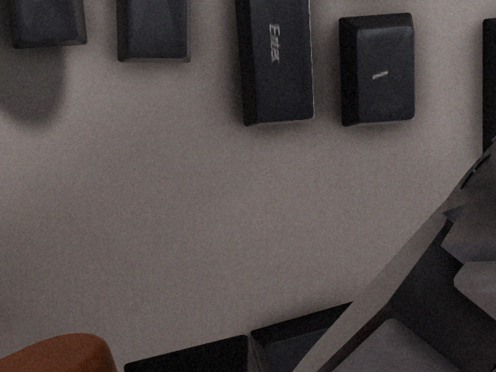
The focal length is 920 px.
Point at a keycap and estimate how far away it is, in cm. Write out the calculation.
Pixel: (274, 67)
Endpoints: (237, 41), (310, 35)
Size in the image = sqrt((310 - 237)**2 + (41 - 35)**2) = 73 px
Actual size ~ 1.8 cm
Distance from the camera = focal length * actual size / size in the image = 920 * 1.8 / 73 = 22.7 cm
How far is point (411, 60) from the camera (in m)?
0.22
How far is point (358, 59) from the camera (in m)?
0.22
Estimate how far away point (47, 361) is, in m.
0.12
